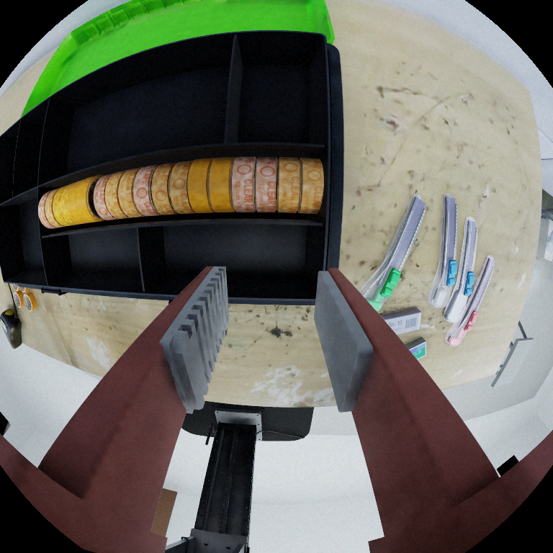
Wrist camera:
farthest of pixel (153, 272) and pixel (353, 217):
Pixel (353, 217).
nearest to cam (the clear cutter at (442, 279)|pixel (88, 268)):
Pixel (88, 268).
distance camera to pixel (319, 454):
1.295 metres.
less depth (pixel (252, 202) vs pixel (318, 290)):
Pixel (318, 290).
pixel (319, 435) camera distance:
1.216 metres.
